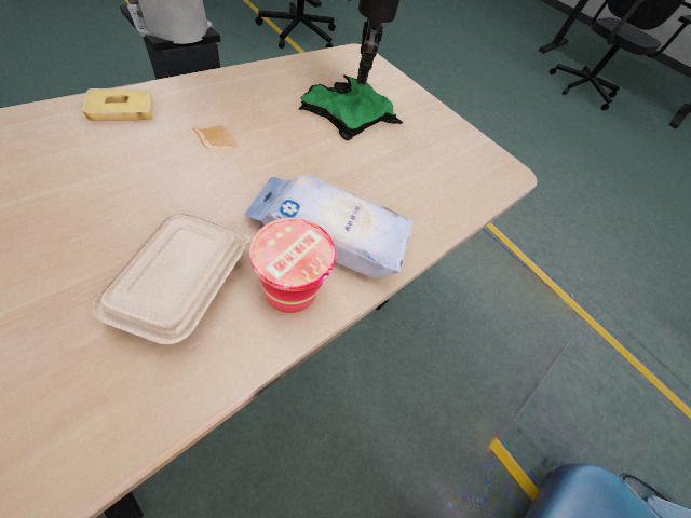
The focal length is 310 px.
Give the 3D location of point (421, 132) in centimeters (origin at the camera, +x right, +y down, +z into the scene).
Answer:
(19.0, -31.7, 78.0)

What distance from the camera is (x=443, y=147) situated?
762mm

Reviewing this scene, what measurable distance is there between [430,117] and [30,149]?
838 mm

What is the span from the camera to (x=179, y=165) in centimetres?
57.5

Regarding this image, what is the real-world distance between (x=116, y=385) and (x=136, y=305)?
9.8 cm

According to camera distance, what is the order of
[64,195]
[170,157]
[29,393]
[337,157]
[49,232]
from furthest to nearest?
[337,157] → [170,157] → [64,195] → [49,232] → [29,393]

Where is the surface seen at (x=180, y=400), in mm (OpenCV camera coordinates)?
(-199, 172, 377)

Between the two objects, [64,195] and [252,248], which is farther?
[64,195]

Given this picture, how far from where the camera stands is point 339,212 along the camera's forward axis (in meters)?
0.496

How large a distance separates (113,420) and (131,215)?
0.997 feet

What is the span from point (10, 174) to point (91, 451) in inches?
18.23

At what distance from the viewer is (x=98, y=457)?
1.100 feet

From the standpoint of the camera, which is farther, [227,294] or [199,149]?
[199,149]

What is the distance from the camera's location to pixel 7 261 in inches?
16.79

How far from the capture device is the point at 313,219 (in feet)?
1.571

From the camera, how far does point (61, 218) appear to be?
0.475 metres

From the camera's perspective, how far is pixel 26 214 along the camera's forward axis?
46.9 centimetres
